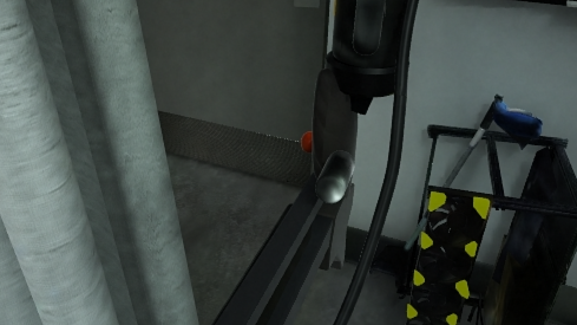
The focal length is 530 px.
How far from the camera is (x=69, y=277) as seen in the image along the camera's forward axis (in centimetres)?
43.1

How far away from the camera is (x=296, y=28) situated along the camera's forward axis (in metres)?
2.007

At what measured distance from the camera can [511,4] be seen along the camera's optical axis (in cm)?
132.5

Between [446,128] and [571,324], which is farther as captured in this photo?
[571,324]

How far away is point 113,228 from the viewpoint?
2.050 ft

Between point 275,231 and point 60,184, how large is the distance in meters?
0.294

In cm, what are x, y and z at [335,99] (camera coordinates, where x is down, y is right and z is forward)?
(-2.2, 1.7, 18.5)

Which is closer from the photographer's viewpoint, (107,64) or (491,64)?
(107,64)

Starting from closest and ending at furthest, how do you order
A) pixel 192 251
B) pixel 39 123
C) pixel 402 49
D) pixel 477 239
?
1. pixel 402 49
2. pixel 39 123
3. pixel 477 239
4. pixel 192 251

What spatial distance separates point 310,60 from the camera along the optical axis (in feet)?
6.705

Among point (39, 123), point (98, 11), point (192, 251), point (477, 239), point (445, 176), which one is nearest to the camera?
point (39, 123)

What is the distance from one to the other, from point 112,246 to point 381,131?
1211mm

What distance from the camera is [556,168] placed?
1.376 meters

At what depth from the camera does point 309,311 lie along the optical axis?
5.627 feet

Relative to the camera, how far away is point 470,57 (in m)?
1.424

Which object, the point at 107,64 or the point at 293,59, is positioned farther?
the point at 293,59

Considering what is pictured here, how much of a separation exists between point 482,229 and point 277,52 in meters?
1.155

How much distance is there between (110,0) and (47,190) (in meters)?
0.168

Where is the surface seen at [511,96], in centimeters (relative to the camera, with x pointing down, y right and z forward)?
(-17.8, 60.1, 143.0)

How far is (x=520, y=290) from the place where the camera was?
4.503ft

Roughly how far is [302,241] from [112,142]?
0.377 meters

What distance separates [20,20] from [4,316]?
32.5 centimetres

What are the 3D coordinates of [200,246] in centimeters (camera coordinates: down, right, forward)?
(31.7, -33.5, 197.9)
